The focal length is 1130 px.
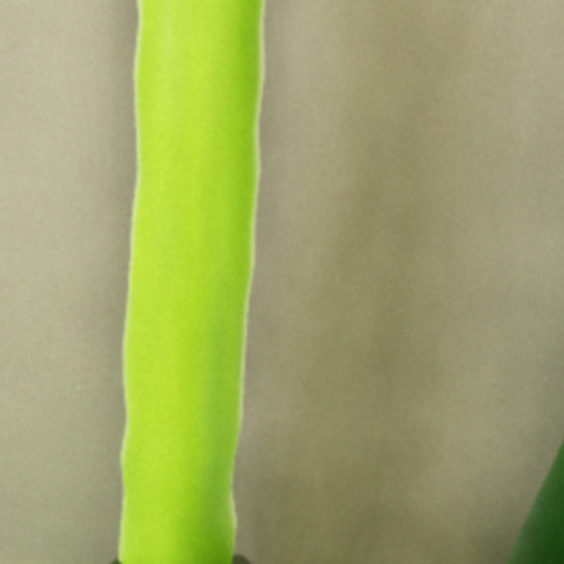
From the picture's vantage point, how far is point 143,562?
0.139 metres

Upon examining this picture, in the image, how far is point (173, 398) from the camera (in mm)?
127

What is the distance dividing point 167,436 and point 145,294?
0.059 ft

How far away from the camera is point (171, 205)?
117 millimetres

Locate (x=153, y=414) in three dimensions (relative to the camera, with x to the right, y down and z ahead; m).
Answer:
(-0.015, 0.015, 0.128)

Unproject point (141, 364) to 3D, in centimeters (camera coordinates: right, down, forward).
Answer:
(-1.6, 0.9, 12.6)

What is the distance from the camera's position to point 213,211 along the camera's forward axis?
11.8 centimetres

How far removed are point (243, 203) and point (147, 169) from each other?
11mm

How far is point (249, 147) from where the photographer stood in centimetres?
11.8

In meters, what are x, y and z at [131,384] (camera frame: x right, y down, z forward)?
(-0.017, 0.012, 0.129)

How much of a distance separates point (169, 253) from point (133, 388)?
0.019 m

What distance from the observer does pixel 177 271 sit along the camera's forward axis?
0.120m

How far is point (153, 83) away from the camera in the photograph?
112mm

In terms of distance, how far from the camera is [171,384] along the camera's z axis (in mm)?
126

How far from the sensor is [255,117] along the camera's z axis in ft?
0.388
